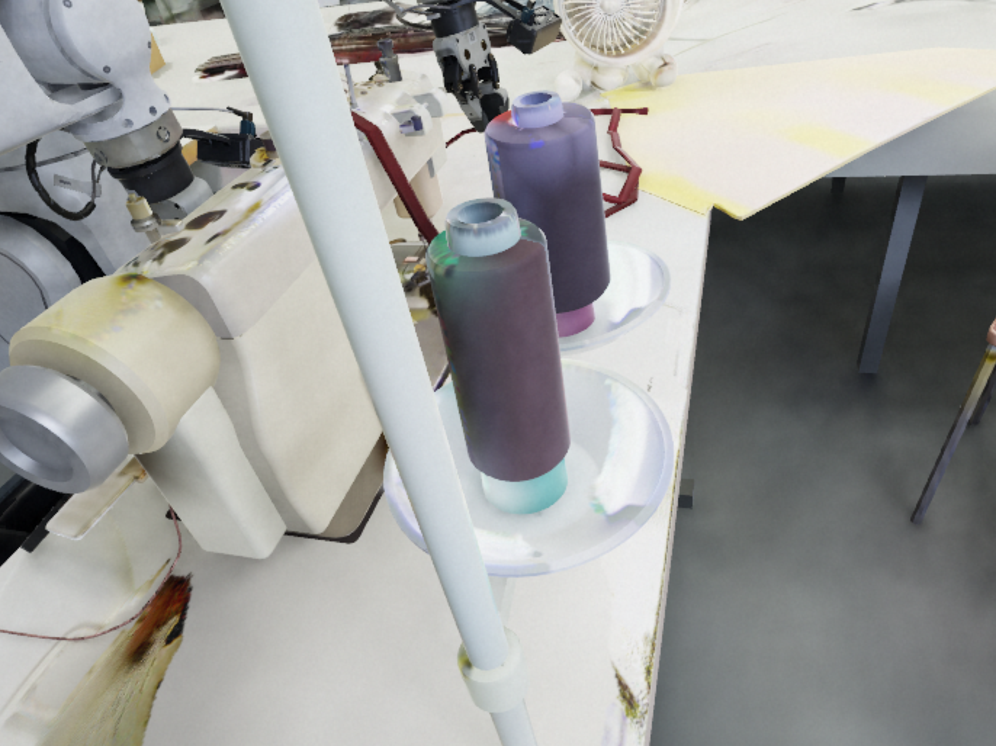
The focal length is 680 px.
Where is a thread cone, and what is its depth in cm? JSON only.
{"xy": [487, 354], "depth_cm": 24.2}
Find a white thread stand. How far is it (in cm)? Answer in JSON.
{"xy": [302, 95], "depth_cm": 12.0}
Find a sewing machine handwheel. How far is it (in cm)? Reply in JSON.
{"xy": [31, 437], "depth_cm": 38.3}
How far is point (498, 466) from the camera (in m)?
0.28
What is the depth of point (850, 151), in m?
0.93
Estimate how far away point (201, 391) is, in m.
0.44
